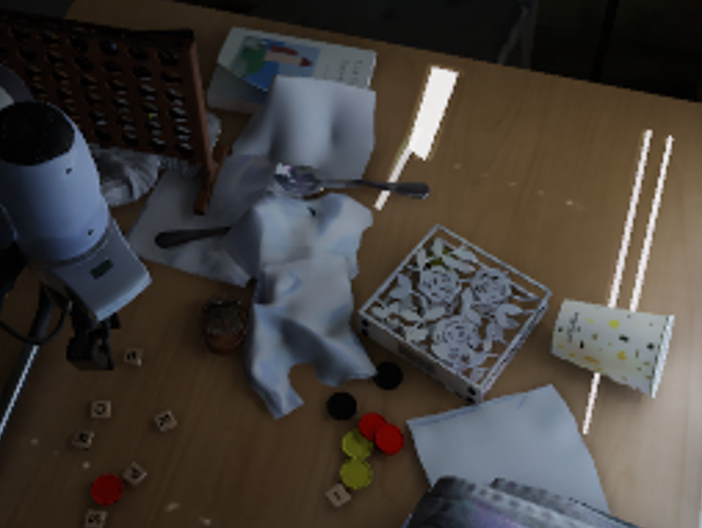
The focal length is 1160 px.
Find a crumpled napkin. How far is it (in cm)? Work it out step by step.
Pixel: (313, 308)
Opposite edges: (243, 349), (348, 322)
Apparent span = √((348 − 243)² + (349 − 322)²) = 108 px
Real span ≈ 11.8 cm
Depth = focal length × real span / apparent span = 1160 × 11.8 / 108 = 126.7 cm
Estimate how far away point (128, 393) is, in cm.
124.4
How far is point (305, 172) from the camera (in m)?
1.415
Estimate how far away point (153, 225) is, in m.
1.382
